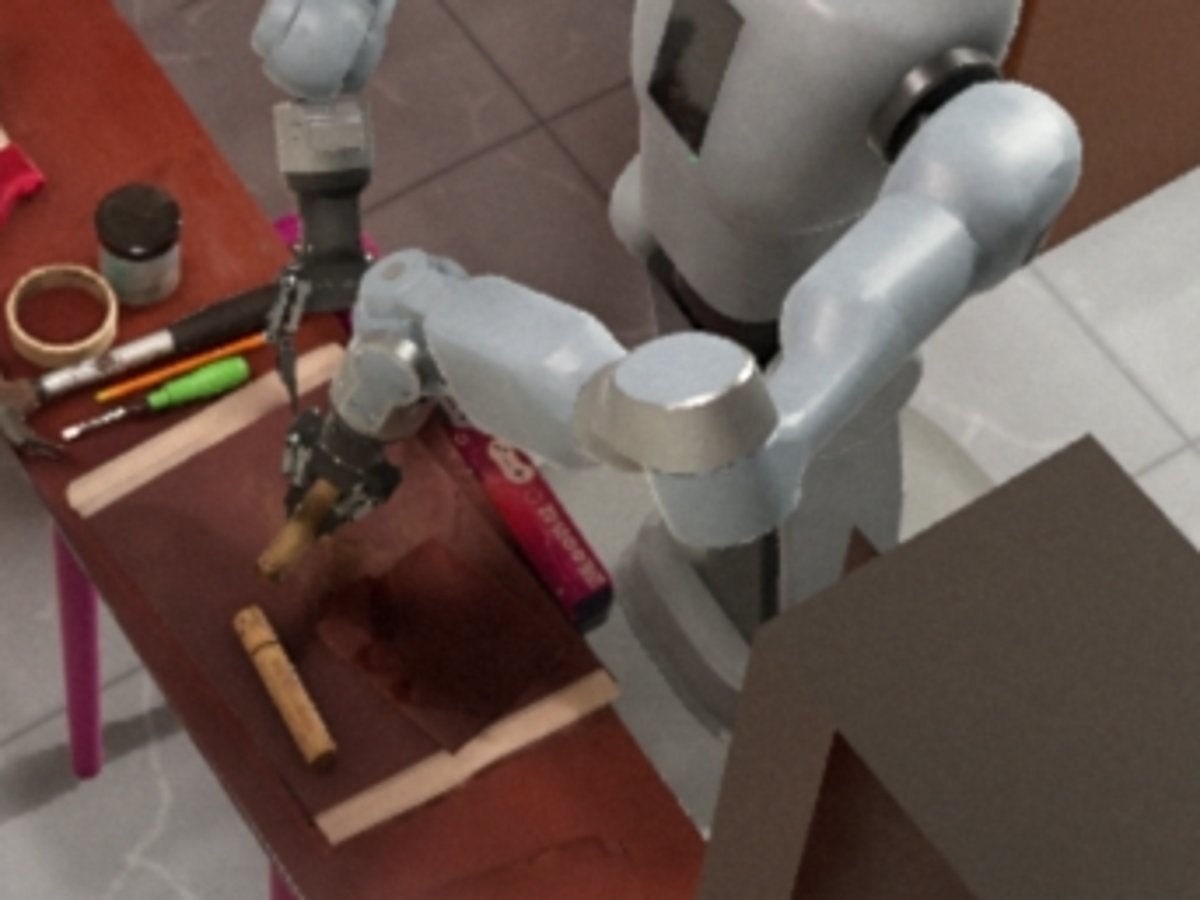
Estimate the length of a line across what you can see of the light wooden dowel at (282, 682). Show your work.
True span ≈ 14.3 cm
Opposite edges: (242, 609), (326, 763)
Apparent span = √((326 - 242)² + (763 - 609)²) = 175 px
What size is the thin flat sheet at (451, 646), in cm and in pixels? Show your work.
True span ≈ 15.2 cm
Opposite edges: (376, 577), (512, 703)
Apparent span = √((512 - 376)² + (703 - 577)²) = 185 px
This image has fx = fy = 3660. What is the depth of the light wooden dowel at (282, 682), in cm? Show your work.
Distance from the camera = focal length · true span / apparent span = 3660 · 14.3 / 175 = 299.1 cm
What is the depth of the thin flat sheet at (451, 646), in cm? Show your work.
Distance from the camera = focal length · true span / apparent span = 3660 · 15.2 / 185 = 300.7 cm
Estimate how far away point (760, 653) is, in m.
1.341
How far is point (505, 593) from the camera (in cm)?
291.0
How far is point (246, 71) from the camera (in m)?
4.128
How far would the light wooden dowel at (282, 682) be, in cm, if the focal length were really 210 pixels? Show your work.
Distance from the camera = focal length · true span / apparent span = 210 · 14.3 / 175 = 17.2 cm
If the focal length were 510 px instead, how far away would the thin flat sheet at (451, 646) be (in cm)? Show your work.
Distance from the camera = focal length · true span / apparent span = 510 · 15.2 / 185 = 41.9 cm
